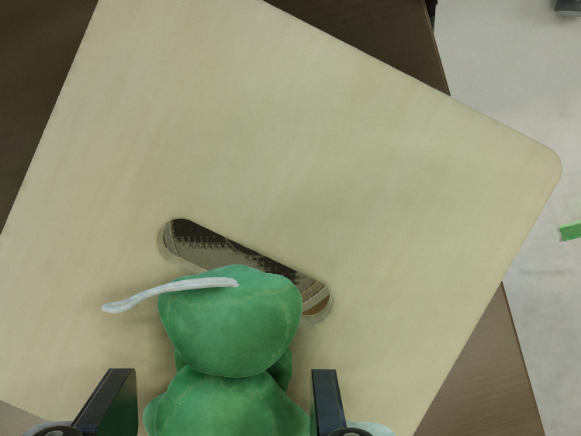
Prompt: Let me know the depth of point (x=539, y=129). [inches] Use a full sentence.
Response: In this image, the depth of point (x=539, y=129) is roughly 39.3 inches.

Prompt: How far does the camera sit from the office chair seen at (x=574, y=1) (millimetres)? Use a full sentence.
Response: The range from the camera to the office chair seen at (x=574, y=1) is 903 millimetres.

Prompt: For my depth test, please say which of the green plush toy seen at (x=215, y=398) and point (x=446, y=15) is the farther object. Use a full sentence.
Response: Of the green plush toy seen at (x=215, y=398) and point (x=446, y=15), the one with the larger depth is point (x=446, y=15).

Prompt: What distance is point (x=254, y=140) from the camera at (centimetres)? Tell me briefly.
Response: Measured from the camera, point (x=254, y=140) is 18.3 centimetres away.

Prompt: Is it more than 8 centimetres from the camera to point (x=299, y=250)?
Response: yes

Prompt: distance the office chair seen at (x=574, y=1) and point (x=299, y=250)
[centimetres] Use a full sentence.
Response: The real-world distance between the office chair seen at (x=574, y=1) and point (x=299, y=250) is approximately 89.1 centimetres.

